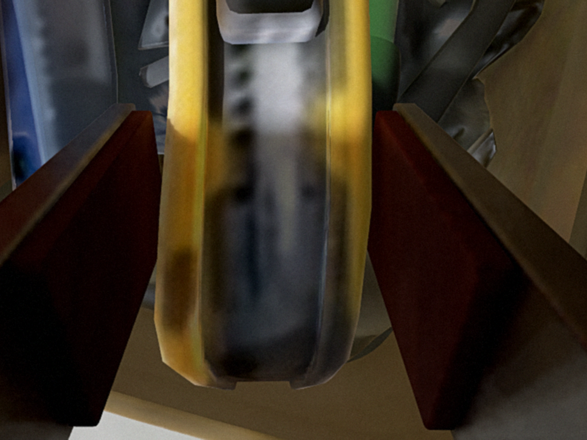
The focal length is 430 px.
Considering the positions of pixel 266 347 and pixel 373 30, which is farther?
pixel 373 30

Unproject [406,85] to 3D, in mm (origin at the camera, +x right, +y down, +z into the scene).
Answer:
(36, -43, 141)

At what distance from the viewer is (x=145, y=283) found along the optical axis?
66 mm

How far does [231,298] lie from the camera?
7.2 cm

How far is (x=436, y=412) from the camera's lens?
0.155ft

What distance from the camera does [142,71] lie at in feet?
0.42

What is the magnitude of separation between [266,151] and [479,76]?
11.4 cm

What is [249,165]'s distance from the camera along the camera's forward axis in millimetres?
73

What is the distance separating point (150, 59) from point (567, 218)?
12.2cm

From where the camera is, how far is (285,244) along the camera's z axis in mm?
73

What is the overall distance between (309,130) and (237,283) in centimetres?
2.9

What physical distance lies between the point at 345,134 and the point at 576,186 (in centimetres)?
6.0

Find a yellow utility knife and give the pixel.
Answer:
(222,267)

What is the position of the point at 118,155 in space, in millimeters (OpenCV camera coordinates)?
(-22, -8, 54)

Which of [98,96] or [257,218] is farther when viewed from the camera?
[98,96]

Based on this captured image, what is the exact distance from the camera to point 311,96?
2.88 inches

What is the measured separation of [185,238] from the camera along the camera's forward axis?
6.6 centimetres

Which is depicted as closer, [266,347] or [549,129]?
[266,347]
